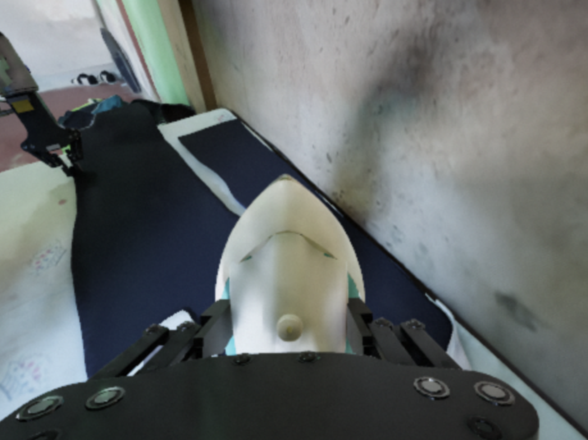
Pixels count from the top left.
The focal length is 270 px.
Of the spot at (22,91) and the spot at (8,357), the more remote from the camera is the spot at (22,91).
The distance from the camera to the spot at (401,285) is 365 mm.
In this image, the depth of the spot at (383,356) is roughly 70 mm.
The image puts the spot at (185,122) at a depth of 701 mm.
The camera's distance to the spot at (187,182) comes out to 532 mm.
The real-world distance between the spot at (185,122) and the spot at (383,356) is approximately 754 mm.
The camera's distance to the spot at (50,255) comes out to 431 mm.
